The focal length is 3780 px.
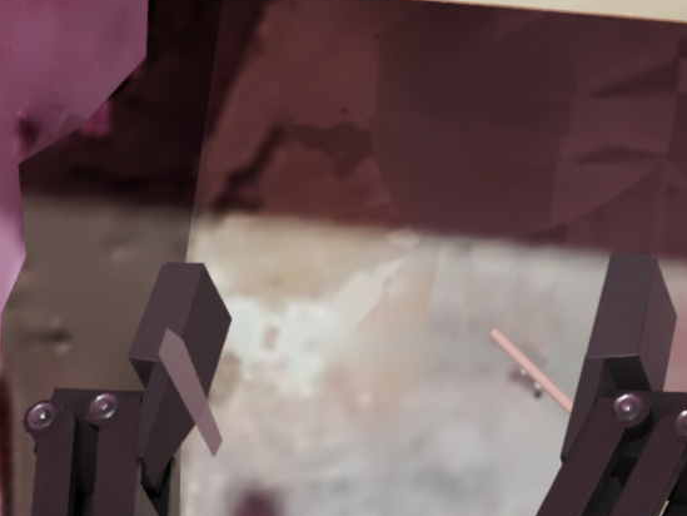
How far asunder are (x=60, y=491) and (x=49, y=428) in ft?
0.041

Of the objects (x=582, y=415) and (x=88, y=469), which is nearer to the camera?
(x=582, y=415)

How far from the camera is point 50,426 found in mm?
588

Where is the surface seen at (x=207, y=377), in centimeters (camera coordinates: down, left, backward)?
(1.9, 2.2, -60.2)

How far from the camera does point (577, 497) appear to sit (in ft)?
1.789

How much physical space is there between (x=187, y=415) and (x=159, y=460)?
0.012 m

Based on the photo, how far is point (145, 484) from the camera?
0.583m

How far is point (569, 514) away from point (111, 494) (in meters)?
0.075

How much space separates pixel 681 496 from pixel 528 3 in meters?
0.098

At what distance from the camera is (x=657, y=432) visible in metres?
0.548

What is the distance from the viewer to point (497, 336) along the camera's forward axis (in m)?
0.846

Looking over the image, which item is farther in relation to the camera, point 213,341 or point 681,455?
point 213,341

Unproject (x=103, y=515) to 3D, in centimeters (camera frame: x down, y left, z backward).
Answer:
(3.9, 3.6, -57.4)

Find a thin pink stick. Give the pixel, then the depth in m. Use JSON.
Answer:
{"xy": [503, 340], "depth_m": 0.845}

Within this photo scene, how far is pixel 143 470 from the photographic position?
0.581 metres

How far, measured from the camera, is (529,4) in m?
0.614

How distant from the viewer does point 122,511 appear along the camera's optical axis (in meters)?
0.573
